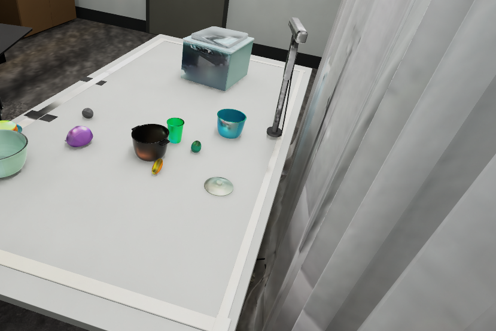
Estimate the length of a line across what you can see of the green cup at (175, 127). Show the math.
True span ≈ 9.1 cm
Opposite edges: (175, 117), (175, 143)
Span in the image = 143 − 117 = 26 px
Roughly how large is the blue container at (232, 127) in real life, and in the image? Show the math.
True span ≈ 10.1 cm
Opposite edges: (217, 123), (244, 123)
Span in the image = 244 − 217 = 27 px
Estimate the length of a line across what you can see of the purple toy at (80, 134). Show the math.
True span ≈ 8.2 cm
Opposite edges: (70, 145), (88, 127)
Span in the image = √((88 − 70)² + (145 − 127)²) = 25 px
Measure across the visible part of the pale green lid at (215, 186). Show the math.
True span ≈ 9.0 cm
Opposite edges: (204, 186), (233, 186)
Span in the image = 233 − 204 = 29 px
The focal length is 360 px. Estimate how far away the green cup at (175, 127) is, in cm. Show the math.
Distance = focal length × true span ÷ span in the image = 360 × 9.1 ÷ 26 = 126.0 cm
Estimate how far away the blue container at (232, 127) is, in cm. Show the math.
Distance = focal length × true span ÷ span in the image = 360 × 10.1 ÷ 27 = 134.7 cm
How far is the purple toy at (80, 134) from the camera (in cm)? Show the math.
Distance = focal length × true span ÷ span in the image = 360 × 8.2 ÷ 25 = 118.1 cm
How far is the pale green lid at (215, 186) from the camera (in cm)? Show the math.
Distance = focal length × true span ÷ span in the image = 360 × 9.0 ÷ 29 = 111.7 cm
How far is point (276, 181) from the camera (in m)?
1.168
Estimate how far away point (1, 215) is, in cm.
89.3
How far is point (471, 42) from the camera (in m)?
0.431
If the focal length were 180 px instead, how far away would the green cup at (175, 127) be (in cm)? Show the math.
Distance = focal length × true span ÷ span in the image = 180 × 9.1 ÷ 26 = 63.0 cm
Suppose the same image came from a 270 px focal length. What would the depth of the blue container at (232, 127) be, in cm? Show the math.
Distance = focal length × true span ÷ span in the image = 270 × 10.1 ÷ 27 = 101.0 cm
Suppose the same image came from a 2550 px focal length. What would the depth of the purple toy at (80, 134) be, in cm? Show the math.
Distance = focal length × true span ÷ span in the image = 2550 × 8.2 ÷ 25 = 836.4 cm
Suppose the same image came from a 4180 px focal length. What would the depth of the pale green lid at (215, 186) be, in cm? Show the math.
Distance = focal length × true span ÷ span in the image = 4180 × 9.0 ÷ 29 = 1297.2 cm
